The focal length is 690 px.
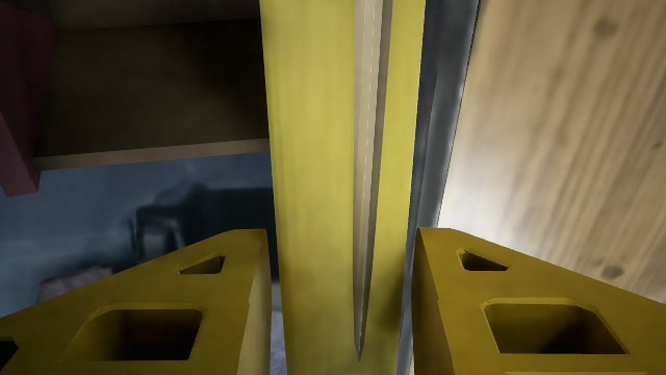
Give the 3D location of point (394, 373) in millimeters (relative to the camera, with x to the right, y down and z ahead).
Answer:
(9, 26, 96)

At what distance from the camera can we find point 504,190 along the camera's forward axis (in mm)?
243

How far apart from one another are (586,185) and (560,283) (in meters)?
0.190

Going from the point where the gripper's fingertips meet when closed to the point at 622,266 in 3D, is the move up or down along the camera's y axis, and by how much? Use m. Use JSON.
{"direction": "down", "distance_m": 0.025}

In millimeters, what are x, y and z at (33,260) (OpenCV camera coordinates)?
(-633, 155, 1468)

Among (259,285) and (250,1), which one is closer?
(259,285)

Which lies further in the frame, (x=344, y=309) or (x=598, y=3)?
(x=598, y=3)

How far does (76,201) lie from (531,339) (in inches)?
54.77

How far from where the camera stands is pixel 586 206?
0.257 meters

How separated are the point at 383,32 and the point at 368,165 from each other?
14 mm

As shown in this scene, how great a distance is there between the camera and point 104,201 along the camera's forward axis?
1371 mm

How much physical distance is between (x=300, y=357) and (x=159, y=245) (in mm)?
1178

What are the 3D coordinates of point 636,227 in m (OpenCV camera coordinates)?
(0.119, 0.016, 0.271)

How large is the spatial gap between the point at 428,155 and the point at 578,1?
6.7 centimetres

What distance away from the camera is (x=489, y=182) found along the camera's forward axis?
24.0cm

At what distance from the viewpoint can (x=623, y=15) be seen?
0.642 feet

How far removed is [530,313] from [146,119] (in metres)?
0.352

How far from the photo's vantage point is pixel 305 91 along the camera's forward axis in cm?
6.3

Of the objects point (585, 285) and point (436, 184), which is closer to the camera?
point (585, 285)

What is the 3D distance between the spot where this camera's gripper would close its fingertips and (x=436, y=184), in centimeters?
15.1

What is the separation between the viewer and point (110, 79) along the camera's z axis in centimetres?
41.8

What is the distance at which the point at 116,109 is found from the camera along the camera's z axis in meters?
0.399

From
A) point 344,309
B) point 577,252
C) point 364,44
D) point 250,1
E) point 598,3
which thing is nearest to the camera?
point 364,44

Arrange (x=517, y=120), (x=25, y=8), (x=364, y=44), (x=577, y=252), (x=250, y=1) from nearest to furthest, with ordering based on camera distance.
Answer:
1. (x=364, y=44)
2. (x=517, y=120)
3. (x=577, y=252)
4. (x=25, y=8)
5. (x=250, y=1)

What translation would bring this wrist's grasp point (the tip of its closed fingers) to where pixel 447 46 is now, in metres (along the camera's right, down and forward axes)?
(0.032, -0.049, 0.107)

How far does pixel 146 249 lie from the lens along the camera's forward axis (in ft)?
4.001

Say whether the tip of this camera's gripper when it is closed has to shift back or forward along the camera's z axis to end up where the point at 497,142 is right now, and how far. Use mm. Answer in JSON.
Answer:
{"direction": "forward", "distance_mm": 134}
